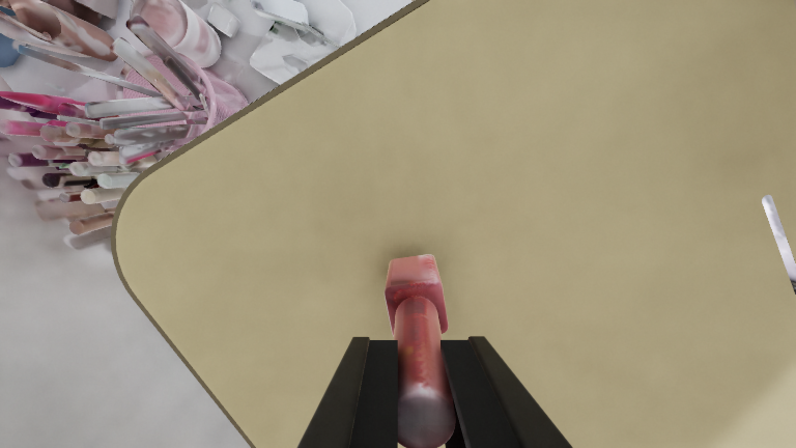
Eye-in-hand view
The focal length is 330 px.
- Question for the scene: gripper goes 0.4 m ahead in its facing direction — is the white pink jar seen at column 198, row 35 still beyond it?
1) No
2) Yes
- 1)
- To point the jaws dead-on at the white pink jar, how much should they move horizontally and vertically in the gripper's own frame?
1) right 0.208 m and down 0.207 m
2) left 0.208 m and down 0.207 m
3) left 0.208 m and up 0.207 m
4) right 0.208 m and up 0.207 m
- 3)
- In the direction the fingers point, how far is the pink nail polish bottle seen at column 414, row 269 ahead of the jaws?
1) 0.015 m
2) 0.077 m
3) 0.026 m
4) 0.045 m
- 4)
